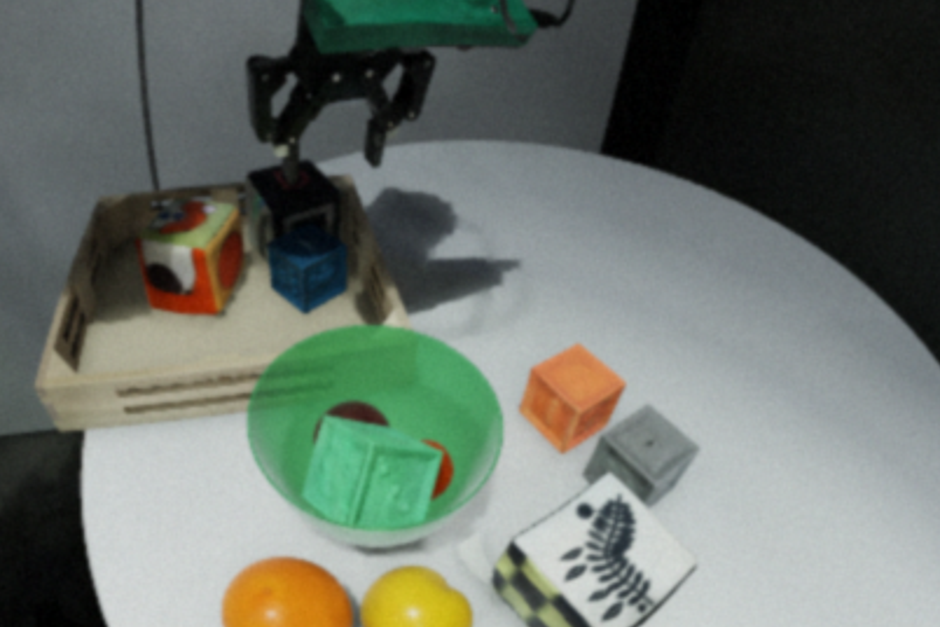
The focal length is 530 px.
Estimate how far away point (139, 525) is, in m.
0.271
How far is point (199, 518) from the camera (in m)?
0.290
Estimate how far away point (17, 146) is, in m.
0.642
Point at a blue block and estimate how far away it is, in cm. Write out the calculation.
Pixel: (321, 265)
Opposite edges: (292, 231), (327, 301)
Apparent size = sqrt((327 - 292)^2 + (301 - 231)^2) = 78 px
Actual size: about 7.4 cm
Depth = focal length * actual size / apparent size = 530 * 7.4 / 78 = 50.3 cm
